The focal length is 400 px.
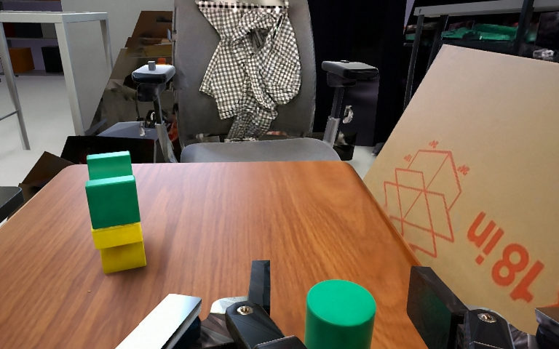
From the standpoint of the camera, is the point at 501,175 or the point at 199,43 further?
the point at 199,43

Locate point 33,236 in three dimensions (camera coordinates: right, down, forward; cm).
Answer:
(-20.0, 5.1, 32.8)

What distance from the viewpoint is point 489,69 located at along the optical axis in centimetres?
38.7

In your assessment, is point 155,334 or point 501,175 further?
point 501,175

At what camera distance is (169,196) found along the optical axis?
0.40 meters

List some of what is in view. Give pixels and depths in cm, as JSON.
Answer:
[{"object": "grey chair", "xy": [236, 66], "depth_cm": 133.3}, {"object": "yellow flat building block", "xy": [127, 237], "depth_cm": 26.2}, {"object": "green arch block", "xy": [116, 183], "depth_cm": 24.6}]

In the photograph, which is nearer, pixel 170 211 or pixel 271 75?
pixel 170 211

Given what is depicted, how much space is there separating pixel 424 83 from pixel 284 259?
31.3cm

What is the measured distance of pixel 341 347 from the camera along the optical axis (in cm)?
16.2

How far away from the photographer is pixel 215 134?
1.41m

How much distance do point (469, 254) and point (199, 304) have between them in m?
0.27

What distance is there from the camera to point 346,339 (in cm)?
16.1

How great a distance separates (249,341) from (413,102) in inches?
18.02

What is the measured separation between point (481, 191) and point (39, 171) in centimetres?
153.5

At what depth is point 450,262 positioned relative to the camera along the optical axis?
337mm

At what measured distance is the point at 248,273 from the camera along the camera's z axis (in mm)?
287

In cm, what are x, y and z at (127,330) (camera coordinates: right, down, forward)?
(-8.9, 9.1, 23.5)

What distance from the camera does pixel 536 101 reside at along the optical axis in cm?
31.5
